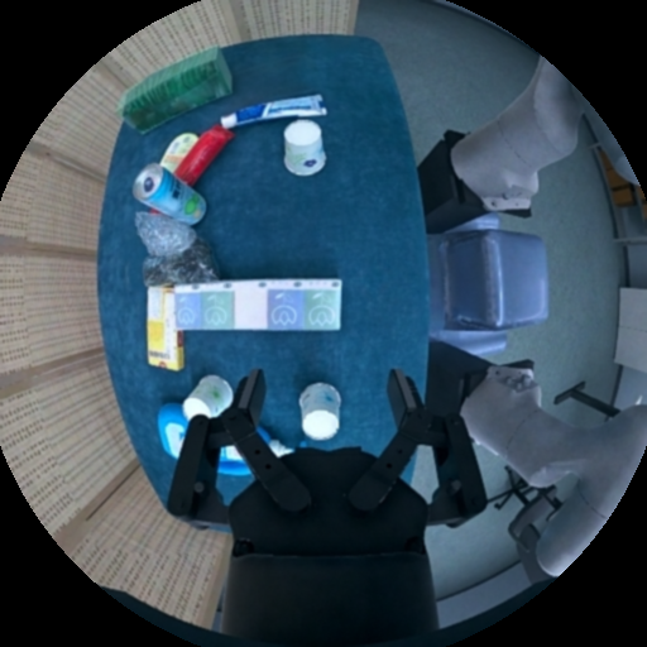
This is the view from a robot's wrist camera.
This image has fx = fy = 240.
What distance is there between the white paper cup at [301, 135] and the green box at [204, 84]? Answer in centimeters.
29.5

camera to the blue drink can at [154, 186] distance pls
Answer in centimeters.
22.0

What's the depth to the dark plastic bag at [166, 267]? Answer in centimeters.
32.2

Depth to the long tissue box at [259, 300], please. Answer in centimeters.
33.7

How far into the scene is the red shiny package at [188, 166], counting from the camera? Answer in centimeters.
30.7

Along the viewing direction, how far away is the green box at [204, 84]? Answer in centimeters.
26.0

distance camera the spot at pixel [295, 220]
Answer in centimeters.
36.7

